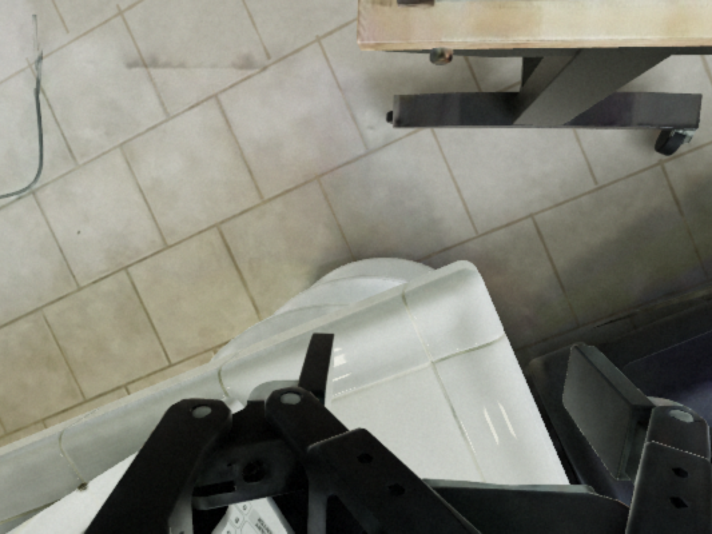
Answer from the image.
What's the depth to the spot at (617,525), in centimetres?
The depth is 8.5 cm.
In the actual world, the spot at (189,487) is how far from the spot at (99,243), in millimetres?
They're about 1499 mm apart.
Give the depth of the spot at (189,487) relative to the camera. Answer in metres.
It's 0.090 m away.
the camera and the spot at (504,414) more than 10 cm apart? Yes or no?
Yes.
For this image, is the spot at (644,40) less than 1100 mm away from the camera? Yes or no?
Yes.
